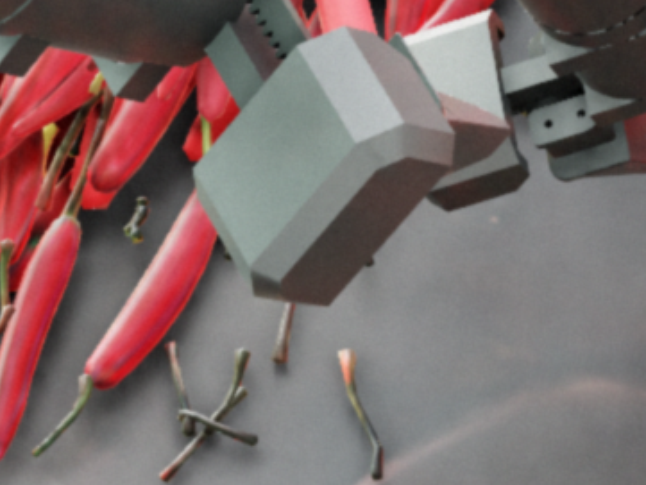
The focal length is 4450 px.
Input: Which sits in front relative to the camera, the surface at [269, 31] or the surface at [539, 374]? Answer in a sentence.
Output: The surface at [269, 31] is the nearer one.
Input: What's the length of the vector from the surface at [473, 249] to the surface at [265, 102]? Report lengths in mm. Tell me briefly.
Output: Somewhere around 535 millimetres.
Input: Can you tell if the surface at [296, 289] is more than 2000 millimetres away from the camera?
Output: No
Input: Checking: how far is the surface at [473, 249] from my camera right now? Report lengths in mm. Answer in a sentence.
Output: The depth is 1609 millimetres.
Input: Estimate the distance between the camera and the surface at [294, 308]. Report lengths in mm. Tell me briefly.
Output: About 1599 millimetres.
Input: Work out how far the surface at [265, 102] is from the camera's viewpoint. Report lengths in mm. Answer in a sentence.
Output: Its depth is about 1080 millimetres.
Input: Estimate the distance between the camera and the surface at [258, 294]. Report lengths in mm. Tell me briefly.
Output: Roughly 1085 millimetres.
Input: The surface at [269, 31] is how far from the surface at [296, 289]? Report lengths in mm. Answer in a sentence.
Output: It's about 66 millimetres.
